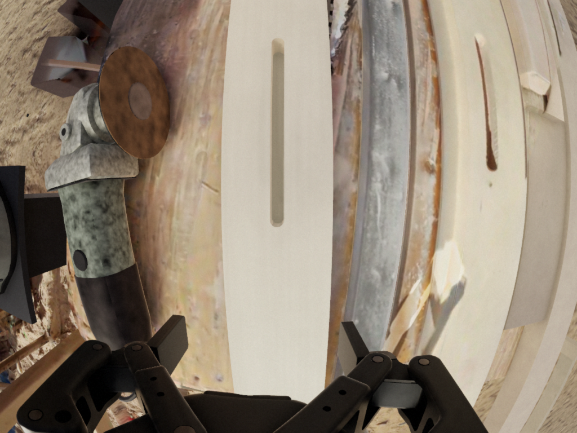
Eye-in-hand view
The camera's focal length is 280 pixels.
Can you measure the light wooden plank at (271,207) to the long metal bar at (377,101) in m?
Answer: 0.141
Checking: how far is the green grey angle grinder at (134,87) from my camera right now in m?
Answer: 0.181
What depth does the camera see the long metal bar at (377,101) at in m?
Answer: 0.236
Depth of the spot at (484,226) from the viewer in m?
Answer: 0.206
